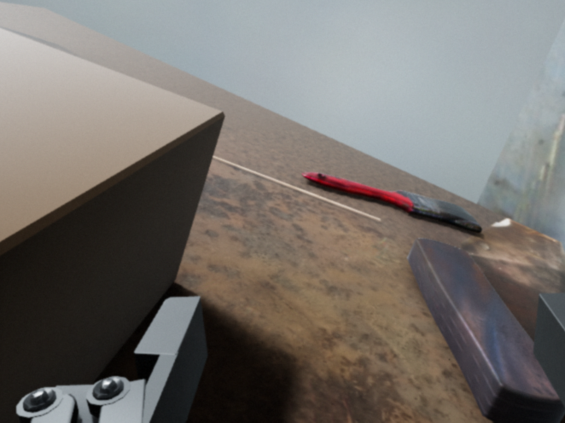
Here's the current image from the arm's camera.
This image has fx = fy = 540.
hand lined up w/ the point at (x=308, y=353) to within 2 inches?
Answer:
No.
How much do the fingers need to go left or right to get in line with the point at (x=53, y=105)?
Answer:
Left: 4.8 inches.
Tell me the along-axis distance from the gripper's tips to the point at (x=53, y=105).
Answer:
4.8 inches.
